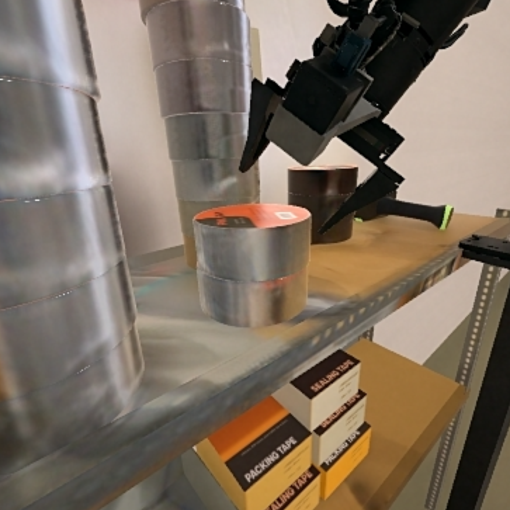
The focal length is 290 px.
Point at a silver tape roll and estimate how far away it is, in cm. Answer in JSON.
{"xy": [274, 228], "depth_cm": 26.3}
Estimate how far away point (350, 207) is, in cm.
24.2
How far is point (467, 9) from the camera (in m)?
0.193
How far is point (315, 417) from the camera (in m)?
0.535
